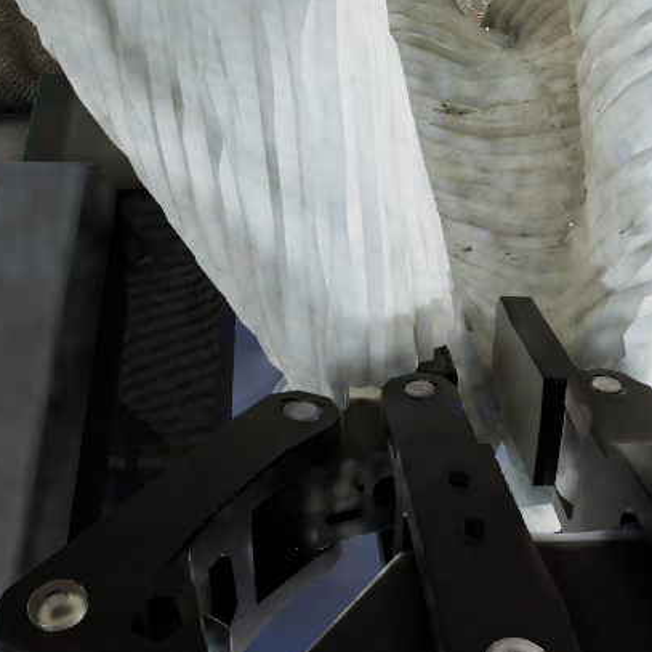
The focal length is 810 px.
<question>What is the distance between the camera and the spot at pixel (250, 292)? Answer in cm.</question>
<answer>approx. 14.0 centimeters</answer>
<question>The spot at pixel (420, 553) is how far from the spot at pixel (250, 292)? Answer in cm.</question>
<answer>approx. 6.5 centimeters</answer>
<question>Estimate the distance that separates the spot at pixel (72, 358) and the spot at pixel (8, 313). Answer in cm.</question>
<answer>approx. 1.9 centimeters</answer>
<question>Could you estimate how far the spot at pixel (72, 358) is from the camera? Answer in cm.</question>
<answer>approx. 19.7 centimeters</answer>
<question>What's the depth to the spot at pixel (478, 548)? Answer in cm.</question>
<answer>approx. 8.6 centimeters</answer>
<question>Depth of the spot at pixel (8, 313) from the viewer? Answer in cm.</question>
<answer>approx. 18.6 centimeters</answer>
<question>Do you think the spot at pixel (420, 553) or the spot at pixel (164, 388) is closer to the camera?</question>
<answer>the spot at pixel (420, 553)</answer>
